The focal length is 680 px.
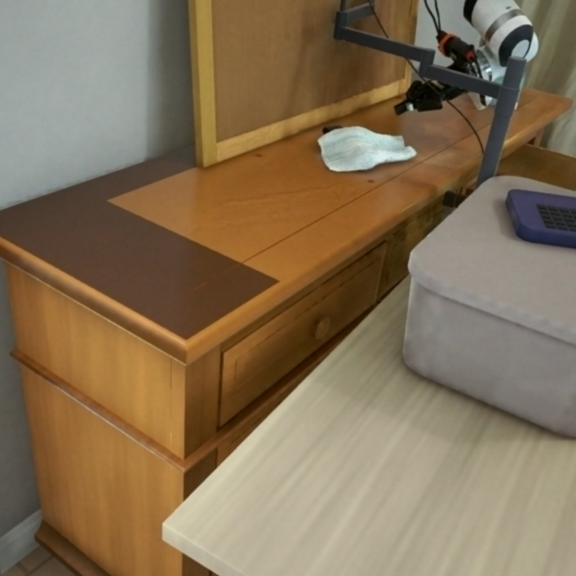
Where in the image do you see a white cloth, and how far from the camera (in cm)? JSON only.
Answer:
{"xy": [336, 149], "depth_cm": 151.1}

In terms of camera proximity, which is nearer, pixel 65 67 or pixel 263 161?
pixel 65 67

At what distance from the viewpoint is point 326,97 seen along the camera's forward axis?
1.69 meters

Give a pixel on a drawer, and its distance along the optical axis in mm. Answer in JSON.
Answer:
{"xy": [347, 292], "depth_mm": 1351}

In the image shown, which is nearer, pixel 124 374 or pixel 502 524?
pixel 502 524

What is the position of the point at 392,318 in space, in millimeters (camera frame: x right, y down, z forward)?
(188, 55, 1216)

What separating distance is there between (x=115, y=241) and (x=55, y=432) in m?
0.46

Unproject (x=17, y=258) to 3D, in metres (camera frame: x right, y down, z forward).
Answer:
(-0.420, -0.046, 1.053)

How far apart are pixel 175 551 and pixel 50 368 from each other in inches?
15.92

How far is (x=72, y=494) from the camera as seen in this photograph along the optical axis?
139.6 cm

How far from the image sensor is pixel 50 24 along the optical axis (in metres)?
1.12

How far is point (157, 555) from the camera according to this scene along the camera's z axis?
127.3 centimetres

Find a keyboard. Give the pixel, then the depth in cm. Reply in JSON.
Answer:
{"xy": [541, 217], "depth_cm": 112.9}

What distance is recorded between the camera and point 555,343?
3.016 ft

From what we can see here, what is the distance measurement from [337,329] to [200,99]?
20.93 inches

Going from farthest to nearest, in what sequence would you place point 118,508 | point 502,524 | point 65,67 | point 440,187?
point 440,187
point 118,508
point 65,67
point 502,524

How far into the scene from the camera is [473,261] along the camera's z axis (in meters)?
1.02

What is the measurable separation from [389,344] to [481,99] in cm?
66.6

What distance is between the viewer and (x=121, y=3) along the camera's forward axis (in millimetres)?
1222

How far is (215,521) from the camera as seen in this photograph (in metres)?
0.80
